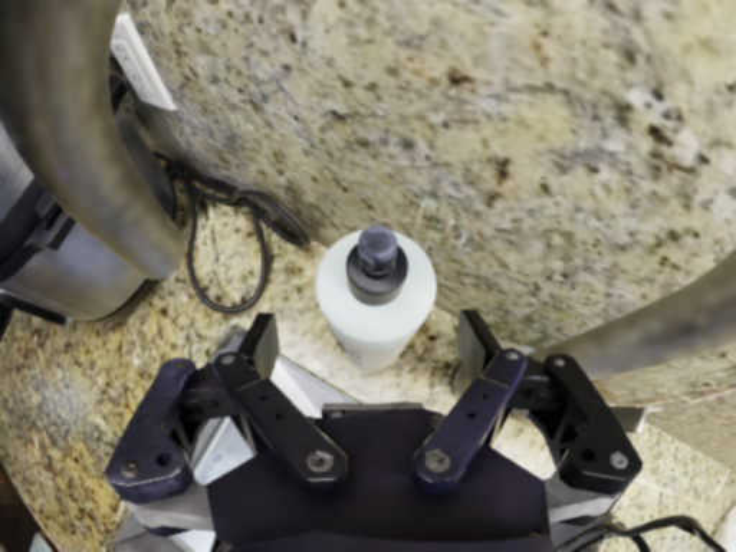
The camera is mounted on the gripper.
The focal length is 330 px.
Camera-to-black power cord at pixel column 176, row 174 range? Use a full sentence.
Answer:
From where the picture was taken, the black power cord at pixel column 176, row 174 is about 384 mm away.
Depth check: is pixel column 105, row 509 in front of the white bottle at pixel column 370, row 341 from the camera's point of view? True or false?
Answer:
False.
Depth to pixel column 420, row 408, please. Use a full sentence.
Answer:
The range from the camera to pixel column 420, row 408 is 94 mm.
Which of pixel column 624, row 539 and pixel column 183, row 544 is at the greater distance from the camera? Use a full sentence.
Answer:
Of pixel column 624, row 539 and pixel column 183, row 544, the one with the larger depth is pixel column 183, row 544.
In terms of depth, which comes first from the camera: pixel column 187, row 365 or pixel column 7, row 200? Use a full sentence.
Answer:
Of pixel column 187, row 365 and pixel column 7, row 200, the lower depth value goes to pixel column 187, row 365.
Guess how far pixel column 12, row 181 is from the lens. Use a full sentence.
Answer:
Measured from the camera, pixel column 12, row 181 is 130 mm away.
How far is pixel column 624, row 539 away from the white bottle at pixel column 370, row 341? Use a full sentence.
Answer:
As the crow flies, pixel column 624, row 539 to the white bottle at pixel column 370, row 341 is 450 mm.
